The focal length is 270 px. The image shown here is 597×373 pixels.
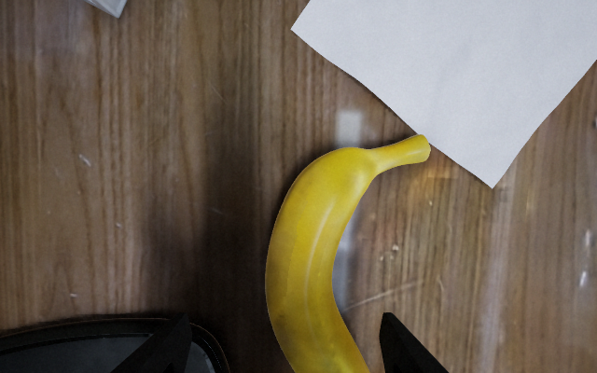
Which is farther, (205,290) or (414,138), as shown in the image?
(205,290)

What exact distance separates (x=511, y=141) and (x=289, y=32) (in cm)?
14.2

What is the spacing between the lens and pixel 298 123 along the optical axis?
15.7 cm

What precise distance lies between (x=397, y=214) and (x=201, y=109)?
131 millimetres

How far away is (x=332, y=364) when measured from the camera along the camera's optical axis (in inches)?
5.07

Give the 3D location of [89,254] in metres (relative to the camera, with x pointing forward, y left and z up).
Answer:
(0.162, 0.127, -0.041)

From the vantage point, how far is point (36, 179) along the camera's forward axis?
16.0 cm

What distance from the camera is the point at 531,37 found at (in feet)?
0.495

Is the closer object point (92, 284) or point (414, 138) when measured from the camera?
point (414, 138)

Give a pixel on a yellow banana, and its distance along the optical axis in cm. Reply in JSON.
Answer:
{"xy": [302, 255], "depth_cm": 12.4}

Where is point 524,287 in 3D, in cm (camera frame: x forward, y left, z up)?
(16.2, -13.7, -6.1)

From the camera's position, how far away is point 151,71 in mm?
155

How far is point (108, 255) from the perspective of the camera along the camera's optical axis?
162 mm

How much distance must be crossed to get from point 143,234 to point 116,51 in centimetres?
10.8

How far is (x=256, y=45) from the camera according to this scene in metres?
0.154

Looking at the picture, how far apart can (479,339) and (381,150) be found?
0.439 ft

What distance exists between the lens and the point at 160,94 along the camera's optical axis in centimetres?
15.6
